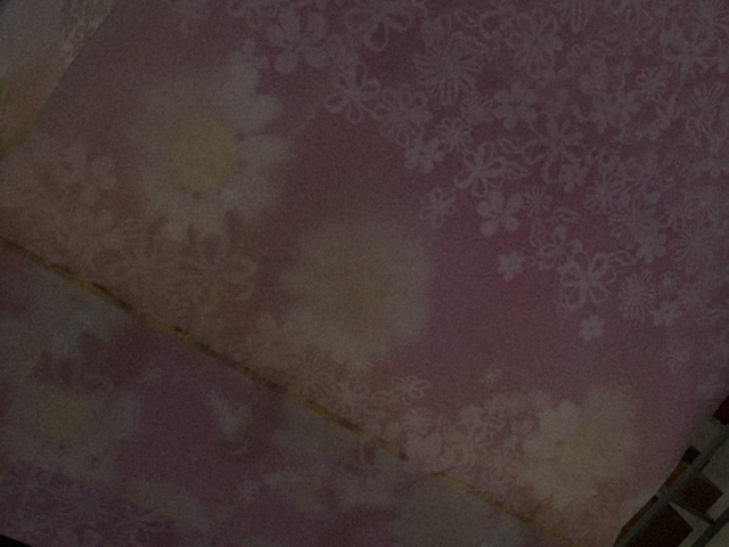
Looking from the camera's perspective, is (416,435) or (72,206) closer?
(72,206)

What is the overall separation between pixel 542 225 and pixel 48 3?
1.933ft

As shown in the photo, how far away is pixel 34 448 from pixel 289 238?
393 mm

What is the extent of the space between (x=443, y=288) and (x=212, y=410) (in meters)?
0.311

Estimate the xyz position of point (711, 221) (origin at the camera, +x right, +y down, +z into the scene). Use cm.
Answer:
(43.5, -6.5, 67.8)

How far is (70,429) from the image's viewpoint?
0.632m

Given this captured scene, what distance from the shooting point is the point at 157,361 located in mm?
620

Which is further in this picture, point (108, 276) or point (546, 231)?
point (546, 231)

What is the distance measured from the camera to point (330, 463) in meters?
0.691

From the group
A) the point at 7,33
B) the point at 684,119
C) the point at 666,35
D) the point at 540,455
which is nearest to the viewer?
the point at 7,33

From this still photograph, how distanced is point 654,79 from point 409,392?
45.6cm

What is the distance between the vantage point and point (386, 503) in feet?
2.352

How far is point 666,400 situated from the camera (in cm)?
73.7

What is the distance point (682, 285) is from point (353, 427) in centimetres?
46.3

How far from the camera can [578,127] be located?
0.597 metres

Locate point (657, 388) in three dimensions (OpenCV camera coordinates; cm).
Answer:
(39.7, 15.5, 73.0)

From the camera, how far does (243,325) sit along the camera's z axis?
2.038ft

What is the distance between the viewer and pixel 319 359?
65.0 centimetres

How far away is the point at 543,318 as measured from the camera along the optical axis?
0.667 meters

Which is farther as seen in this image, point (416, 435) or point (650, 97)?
point (416, 435)

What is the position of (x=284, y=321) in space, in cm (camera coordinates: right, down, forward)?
(-9.3, 5.6, 62.5)

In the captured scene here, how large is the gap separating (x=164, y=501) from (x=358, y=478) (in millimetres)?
245

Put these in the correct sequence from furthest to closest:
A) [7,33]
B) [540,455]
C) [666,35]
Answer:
[540,455], [666,35], [7,33]
